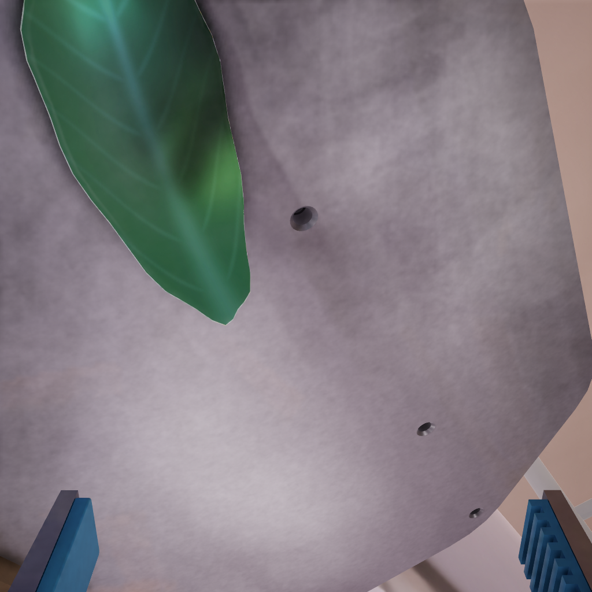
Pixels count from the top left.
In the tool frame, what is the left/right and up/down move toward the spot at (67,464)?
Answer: Left 11.8 cm / down 11.8 cm.
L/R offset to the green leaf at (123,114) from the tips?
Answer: Left 6.2 cm.
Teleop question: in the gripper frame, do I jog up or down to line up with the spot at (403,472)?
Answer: Down.
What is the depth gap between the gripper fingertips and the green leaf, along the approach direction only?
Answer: 12.7 cm.
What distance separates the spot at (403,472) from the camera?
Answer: 46.1 cm.
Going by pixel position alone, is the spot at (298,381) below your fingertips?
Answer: No.
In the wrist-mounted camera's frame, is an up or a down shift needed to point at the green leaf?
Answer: Up.
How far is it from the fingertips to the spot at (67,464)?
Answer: 23.7 cm.
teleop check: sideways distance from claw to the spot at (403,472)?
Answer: Right 6.8 cm.
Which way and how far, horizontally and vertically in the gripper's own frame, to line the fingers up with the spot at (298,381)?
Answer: Left 0.2 cm / down 8.8 cm.
